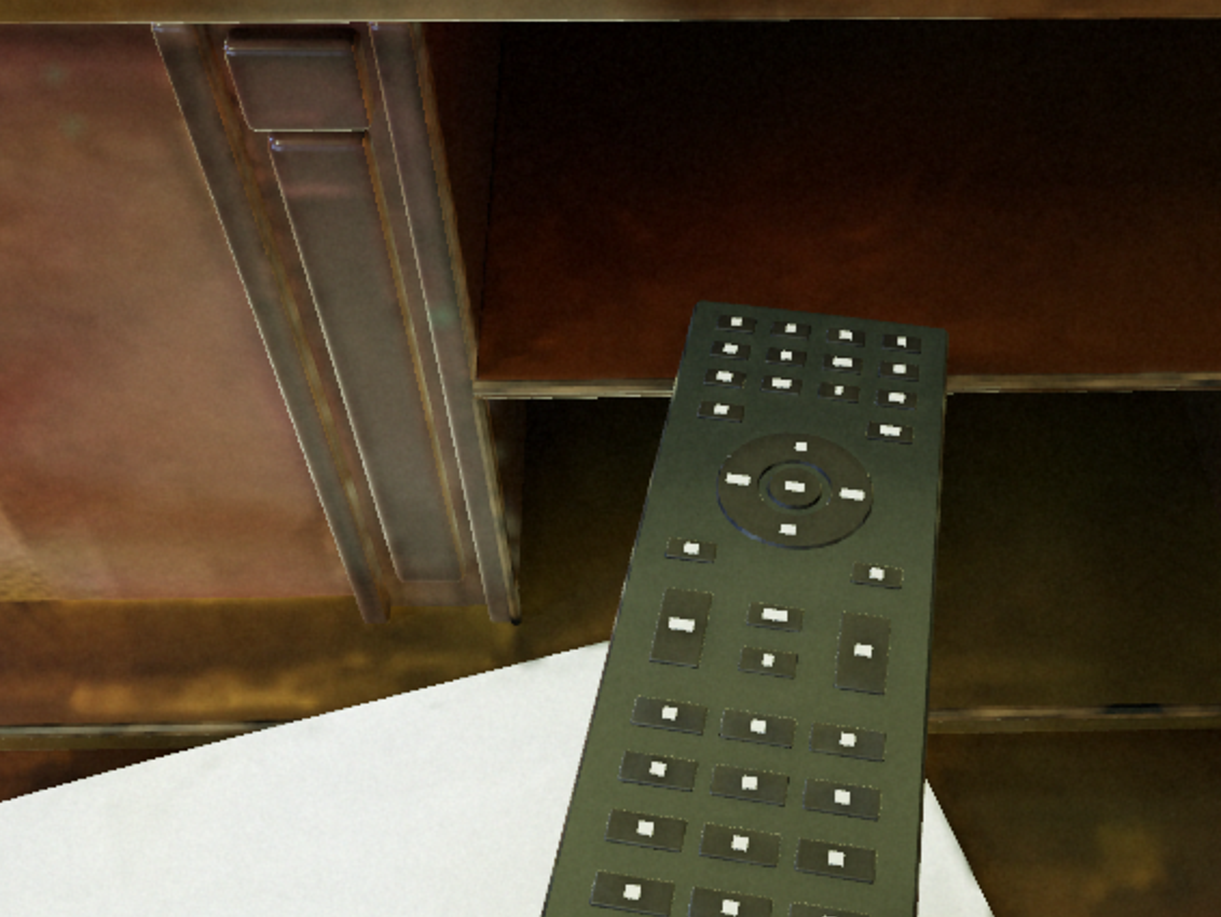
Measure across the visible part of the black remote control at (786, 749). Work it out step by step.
Actual size: about 5.0 cm
Edge pixels: (589, 725), (925, 766)
Apparent size = sqrt((925 - 589)^2 + (766 - 725)^2) = 338 px
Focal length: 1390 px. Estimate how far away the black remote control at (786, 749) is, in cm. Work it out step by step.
Distance = focal length * actual size / apparent size = 1390 * 5.0 / 338 = 20.6 cm
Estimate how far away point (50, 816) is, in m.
0.388
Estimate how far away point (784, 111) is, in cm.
38.1
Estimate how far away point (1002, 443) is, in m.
0.464
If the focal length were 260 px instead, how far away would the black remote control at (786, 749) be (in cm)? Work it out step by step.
Distance = focal length * actual size / apparent size = 260 * 5.0 / 338 = 3.8 cm
